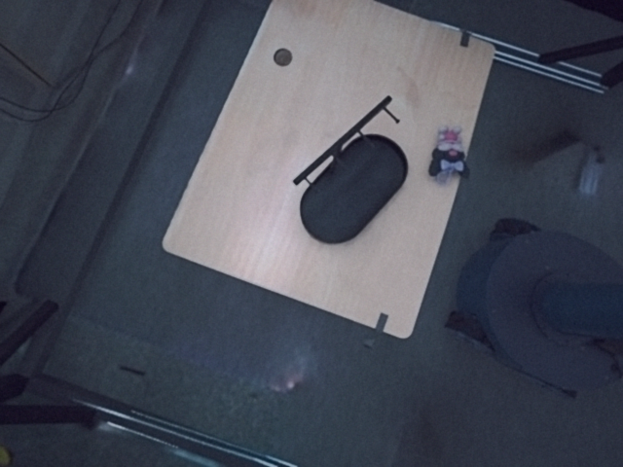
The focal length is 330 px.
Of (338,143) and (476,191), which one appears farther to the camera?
(476,191)

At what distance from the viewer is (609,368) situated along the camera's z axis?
1.111 m

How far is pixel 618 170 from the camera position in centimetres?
153.1

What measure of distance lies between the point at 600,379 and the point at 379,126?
1143mm

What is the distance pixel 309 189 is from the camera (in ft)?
2.491

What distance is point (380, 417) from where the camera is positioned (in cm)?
129.8

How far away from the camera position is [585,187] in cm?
150.8

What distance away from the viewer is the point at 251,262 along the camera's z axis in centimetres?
74.1

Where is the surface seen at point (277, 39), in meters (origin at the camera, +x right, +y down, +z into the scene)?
(-0.086, -0.495, 0.835)

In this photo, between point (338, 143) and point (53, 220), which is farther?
point (53, 220)

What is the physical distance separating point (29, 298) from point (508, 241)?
1.851 metres

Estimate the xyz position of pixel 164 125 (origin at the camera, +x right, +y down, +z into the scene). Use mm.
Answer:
(-644, -473, 1439)

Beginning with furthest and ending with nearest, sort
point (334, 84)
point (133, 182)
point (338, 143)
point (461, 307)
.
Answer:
point (133, 182) > point (461, 307) > point (334, 84) > point (338, 143)

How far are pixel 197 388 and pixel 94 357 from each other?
41.5 cm

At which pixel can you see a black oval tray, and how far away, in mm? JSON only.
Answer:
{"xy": [351, 169], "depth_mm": 788}

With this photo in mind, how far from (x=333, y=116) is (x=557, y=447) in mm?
1568

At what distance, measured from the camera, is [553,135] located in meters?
1.540

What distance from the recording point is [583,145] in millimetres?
1541
